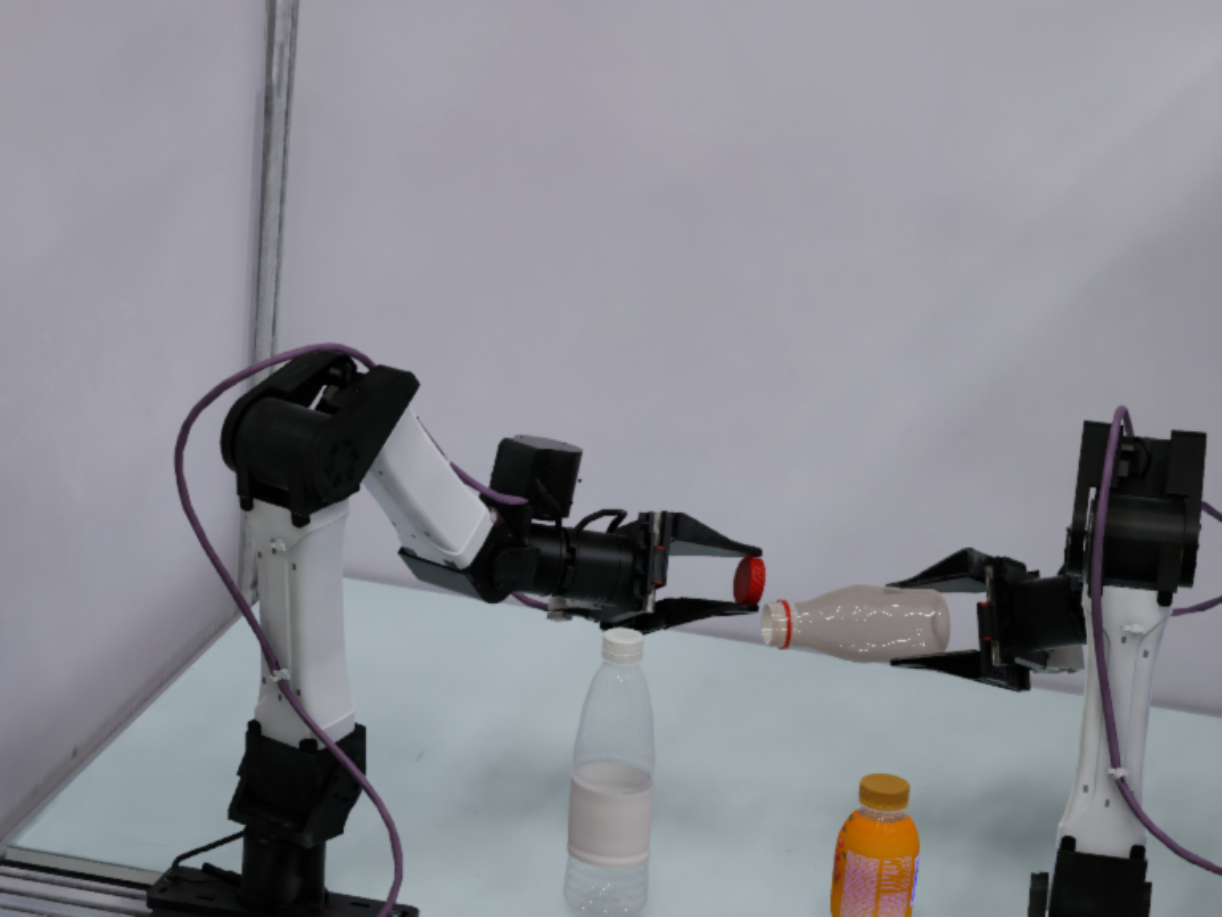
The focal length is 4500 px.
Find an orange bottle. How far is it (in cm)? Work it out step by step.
Pixel: (883, 889)
Endpoints: (833, 855), (918, 861)
Size in pixels = sqrt((918 - 833)^2 + (861 - 855)^2) = 85 px
Actual size: about 6.6 cm
Depth = focal length * actual size / size in pixels = 4500 * 6.6 / 85 = 349.4 cm
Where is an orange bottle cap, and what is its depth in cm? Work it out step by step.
Pixel: (885, 796)
Endpoints: (859, 790), (909, 790)
Size in pixels = 909 - 859 = 50 px
Actual size: about 3.9 cm
Depth = focal length * actual size / size in pixels = 4500 * 3.9 / 50 = 351.0 cm
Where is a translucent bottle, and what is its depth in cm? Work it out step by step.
Pixel: (893, 620)
Endpoints: (760, 624), (949, 624)
Size in pixels = 949 - 760 = 189 px
Actual size: about 15.2 cm
Depth = focal length * actual size / size in pixels = 4500 * 15.2 / 189 = 361.9 cm
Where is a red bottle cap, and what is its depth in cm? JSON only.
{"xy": [750, 572], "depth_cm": 358.0}
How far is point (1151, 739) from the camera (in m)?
3.96
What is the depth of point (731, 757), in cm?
385.1
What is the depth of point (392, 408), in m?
3.31
